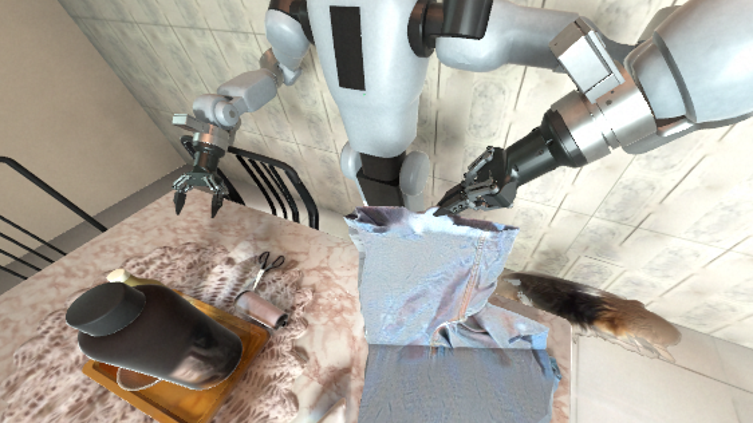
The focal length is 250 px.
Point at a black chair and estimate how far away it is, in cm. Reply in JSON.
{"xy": [11, 162], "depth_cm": 85.1}
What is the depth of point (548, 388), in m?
0.510
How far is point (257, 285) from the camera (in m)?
0.686
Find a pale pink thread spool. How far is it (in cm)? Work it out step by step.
Pixel: (245, 301)
Edge pixels: (237, 297), (286, 323)
Size in pixels = √((286 - 237)² + (323 - 297)²) = 55 px
Physical size ≈ 13.6 cm
Depth = focal length · physical size / size in pixels = 250 · 13.6 / 55 = 61.8 cm
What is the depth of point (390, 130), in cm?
64.9
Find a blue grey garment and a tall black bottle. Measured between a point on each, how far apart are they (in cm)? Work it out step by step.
Blue grey garment: pixel (420, 399), depth ≈ 50.2 cm
Tall black bottle: pixel (200, 342), depth ≈ 44.5 cm
Gap in the image plane ≈ 41.1 cm
Depth gap = 50.2 - 44.5 = 5.7 cm
Straight-line distance = √(gap in the image plane² + depth gap²) = √(41.1² + 5.7²) = 41.5 cm
